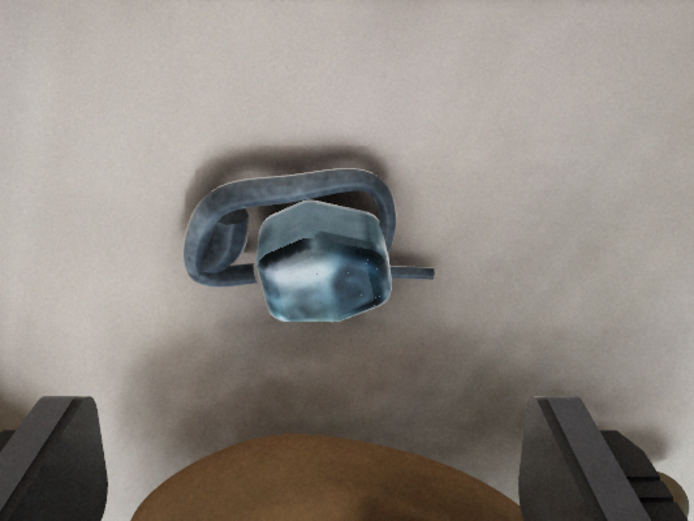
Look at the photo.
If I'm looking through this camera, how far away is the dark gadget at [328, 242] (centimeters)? The depth is 17.7 centimeters.
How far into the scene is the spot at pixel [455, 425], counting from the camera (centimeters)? Estimated at 25.8 centimeters.
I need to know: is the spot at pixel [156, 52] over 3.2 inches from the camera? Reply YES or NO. YES.
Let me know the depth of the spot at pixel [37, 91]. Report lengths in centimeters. The camera is 17.1 centimeters from the spot at pixel [37, 91].
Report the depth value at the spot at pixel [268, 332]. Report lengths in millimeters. About 226 millimeters from the camera.
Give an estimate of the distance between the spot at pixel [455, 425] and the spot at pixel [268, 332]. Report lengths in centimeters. About 8.0 centimeters apart.
